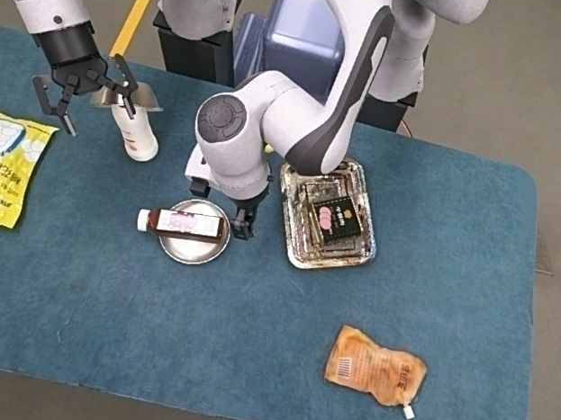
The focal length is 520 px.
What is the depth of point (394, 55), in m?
1.176
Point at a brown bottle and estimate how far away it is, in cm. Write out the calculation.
Position in the image: (189, 221)
Edges: (183, 239), (187, 212)
Size in pixels = √((187 − 183)² + (239 − 212)²) = 27 px
Actual size ≈ 5.7 cm
Distance from the camera = focal length × actual size ÷ size in pixels = 520 × 5.7 ÷ 27 = 109.8 cm
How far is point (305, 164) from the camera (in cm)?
73.4
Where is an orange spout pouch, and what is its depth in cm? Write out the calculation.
Position in the image: (357, 357)
Edges: (332, 350), (417, 389)
Size in pixels = √((417 − 332)² + (389 − 350)²) = 94 px
Actual size ≈ 18.6 cm
Distance from the camera = focal length × actual size ÷ size in pixels = 520 × 18.6 ÷ 94 = 102.9 cm
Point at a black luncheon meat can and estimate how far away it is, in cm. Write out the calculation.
Position in the image: (337, 216)
Edges: (312, 226), (358, 215)
Size in pixels = √((358 − 312)² + (226 − 215)²) = 47 px
Actual size ≈ 10.5 cm
Distance from the camera = focal length × actual size ÷ size in pixels = 520 × 10.5 ÷ 47 = 116.2 cm
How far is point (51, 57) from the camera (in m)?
0.780
